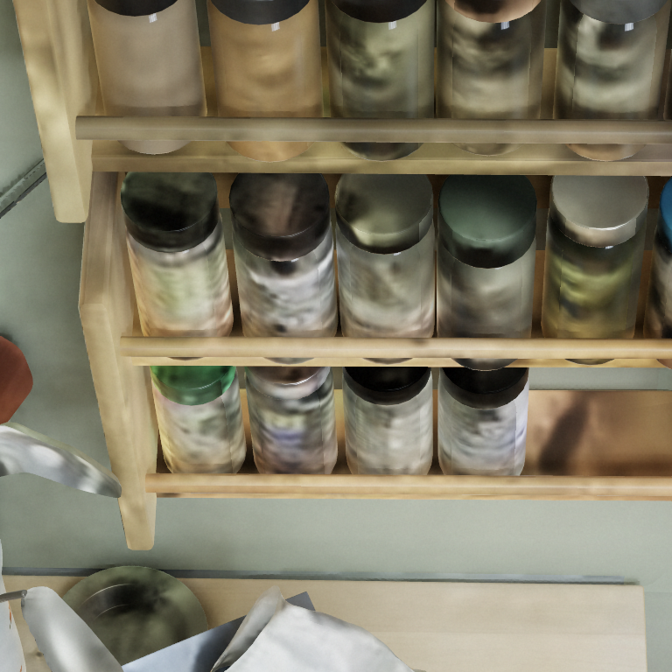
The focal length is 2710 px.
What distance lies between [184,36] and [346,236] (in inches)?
5.64

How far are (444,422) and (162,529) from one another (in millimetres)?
274

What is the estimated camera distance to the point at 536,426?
4.612 feet

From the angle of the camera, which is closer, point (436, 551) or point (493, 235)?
point (493, 235)

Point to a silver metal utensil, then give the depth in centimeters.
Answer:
[57,643], 128.4 centimeters

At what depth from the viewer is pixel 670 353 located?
4.030 ft

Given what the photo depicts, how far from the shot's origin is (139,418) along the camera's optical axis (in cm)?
132.2

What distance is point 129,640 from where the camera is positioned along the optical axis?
61.76 inches

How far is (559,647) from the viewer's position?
5.126 ft

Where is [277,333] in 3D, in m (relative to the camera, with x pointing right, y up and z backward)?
(-0.027, 0.001, -1.256)

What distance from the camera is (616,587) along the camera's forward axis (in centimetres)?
158.2

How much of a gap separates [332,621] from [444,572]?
267mm

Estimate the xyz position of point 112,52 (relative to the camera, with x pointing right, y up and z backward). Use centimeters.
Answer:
(-9.1, 11.5, -110.1)

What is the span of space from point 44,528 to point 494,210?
47.2 cm

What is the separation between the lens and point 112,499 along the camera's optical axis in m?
1.533

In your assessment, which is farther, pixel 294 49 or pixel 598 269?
pixel 598 269

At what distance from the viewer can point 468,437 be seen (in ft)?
4.388

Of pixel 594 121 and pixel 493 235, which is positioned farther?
pixel 493 235
